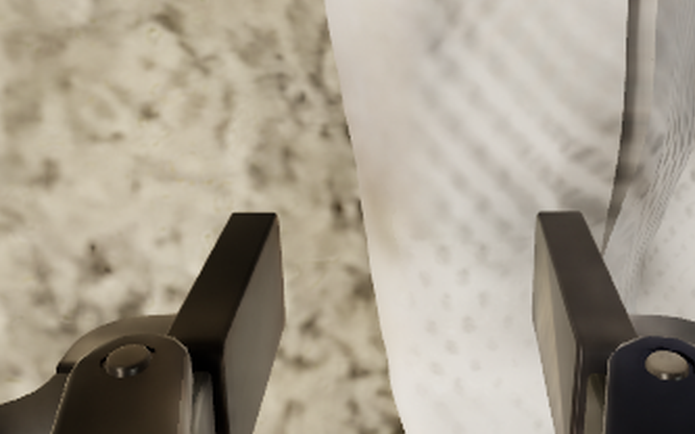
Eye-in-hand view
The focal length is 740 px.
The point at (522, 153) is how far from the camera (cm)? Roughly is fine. It's about 12 cm away.
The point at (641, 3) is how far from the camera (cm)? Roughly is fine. It's about 12 cm away.
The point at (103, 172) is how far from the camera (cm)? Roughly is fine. It's about 18 cm away.
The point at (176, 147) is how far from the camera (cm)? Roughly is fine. It's about 18 cm away.
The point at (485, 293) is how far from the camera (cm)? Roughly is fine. It's about 13 cm away.
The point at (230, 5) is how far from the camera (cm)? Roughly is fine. It's about 18 cm away.
